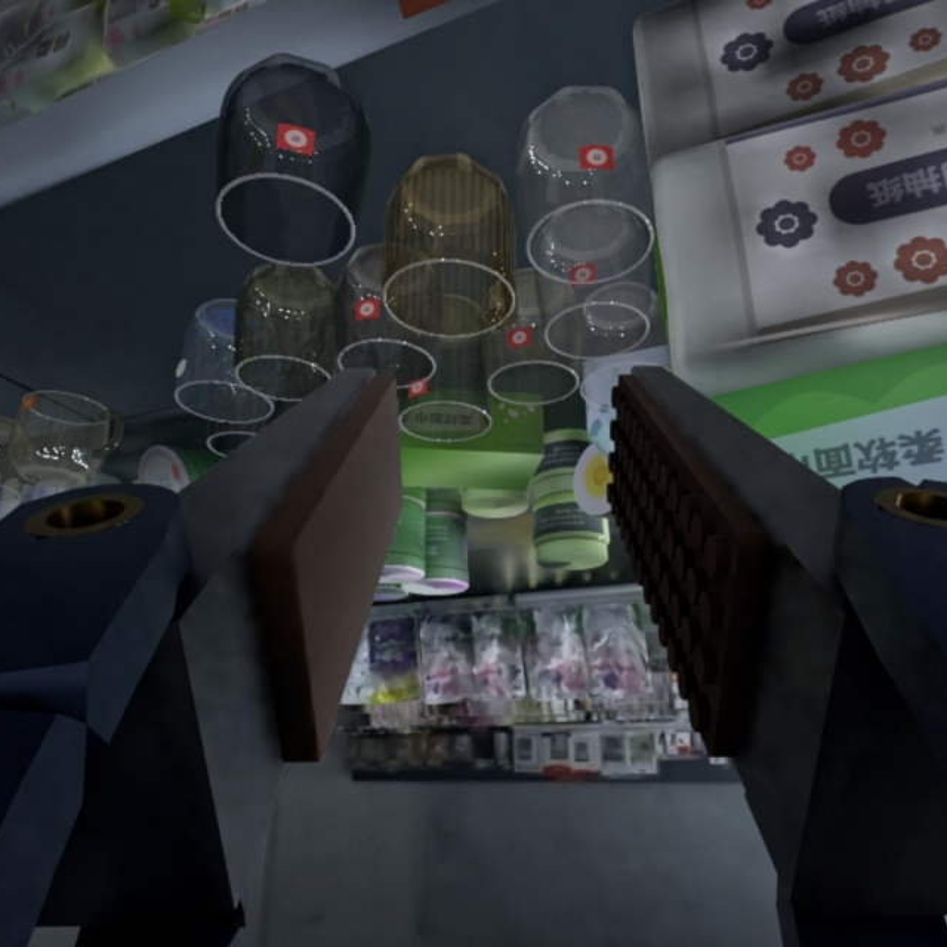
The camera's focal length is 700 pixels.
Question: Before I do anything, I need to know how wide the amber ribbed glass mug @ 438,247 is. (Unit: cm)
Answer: ~8.6 cm

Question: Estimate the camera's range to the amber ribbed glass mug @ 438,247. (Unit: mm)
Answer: ~419 mm

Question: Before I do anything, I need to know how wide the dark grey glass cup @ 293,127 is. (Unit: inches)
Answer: ~3.2 in

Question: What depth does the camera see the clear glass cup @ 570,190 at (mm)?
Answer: ~381 mm

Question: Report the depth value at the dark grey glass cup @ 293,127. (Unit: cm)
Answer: ~36.4 cm

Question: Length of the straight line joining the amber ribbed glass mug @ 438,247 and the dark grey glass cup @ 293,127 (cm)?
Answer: ~10.0 cm

